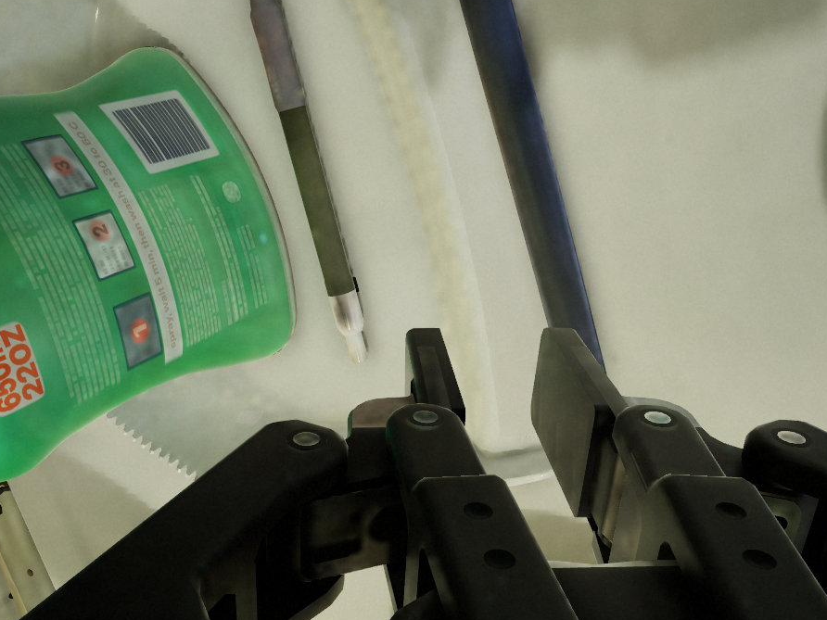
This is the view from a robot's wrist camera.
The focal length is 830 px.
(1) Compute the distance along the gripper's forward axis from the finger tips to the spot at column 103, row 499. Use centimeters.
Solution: 22.3
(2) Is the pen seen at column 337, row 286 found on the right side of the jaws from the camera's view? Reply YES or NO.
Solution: NO
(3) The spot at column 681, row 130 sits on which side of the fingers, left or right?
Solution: right
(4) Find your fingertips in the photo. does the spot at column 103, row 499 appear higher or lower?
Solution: lower
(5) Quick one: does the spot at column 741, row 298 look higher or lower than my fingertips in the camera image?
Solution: higher
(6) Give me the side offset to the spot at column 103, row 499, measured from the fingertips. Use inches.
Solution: left 6.2
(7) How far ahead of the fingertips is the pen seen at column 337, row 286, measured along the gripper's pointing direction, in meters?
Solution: 0.135
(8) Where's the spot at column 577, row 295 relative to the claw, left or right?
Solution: right
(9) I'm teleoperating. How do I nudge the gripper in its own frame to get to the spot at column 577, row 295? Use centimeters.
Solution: right 4.8; down 2.1; forward 9.8
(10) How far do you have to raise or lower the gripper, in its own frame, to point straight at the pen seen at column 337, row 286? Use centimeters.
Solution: down 3.0
